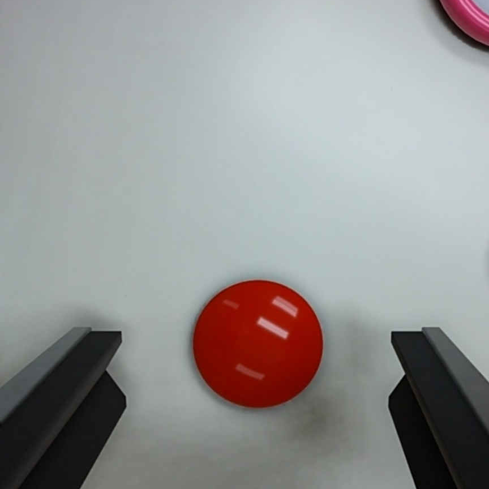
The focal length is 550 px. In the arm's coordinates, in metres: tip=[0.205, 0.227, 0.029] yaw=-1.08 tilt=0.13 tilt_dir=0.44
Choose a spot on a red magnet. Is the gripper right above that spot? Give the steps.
Red magnet: pixel (267, 340)
Where the gripper would land: (261, 340)
Error right in the image ≈ 0.001 m
Error up in the image ≈ 0.000 m
Image right, in the arm's axes = (cos(yaw), sin(yaw)) = (cos(-1.08), sin(-1.08)) = (0.471, -0.882)
Image up, in the arm's axes = (-sin(yaw), cos(yaw)) = (0.882, 0.471)
Move = error right * image right + error up * image up = 0.001 * (0.471, -0.882) + 0.000 * (0.882, 0.471) = (0.000, -0.001) m
Target = tip + move = (0.205, 0.227) + (0.000, -0.001) = (0.205, 0.226) m
Distance to move = sqrt(0.000^2 + (-0.001)^2) = 0.001 m
Lined up (within 0.02 m)? 0.001 < 0.02, so yes
